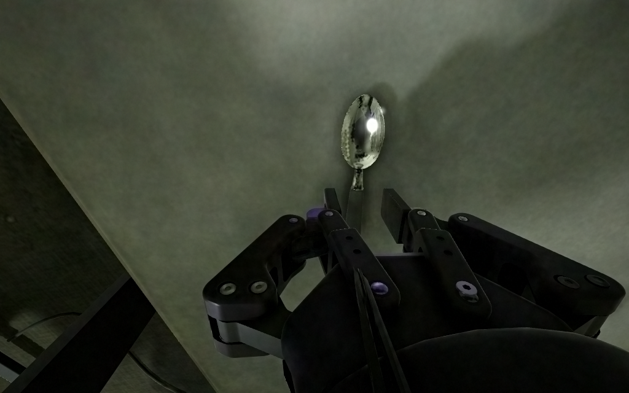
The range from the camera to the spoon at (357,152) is 180 mm.
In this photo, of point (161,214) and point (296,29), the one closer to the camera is point (296,29).
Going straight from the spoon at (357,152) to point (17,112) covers 239 mm.
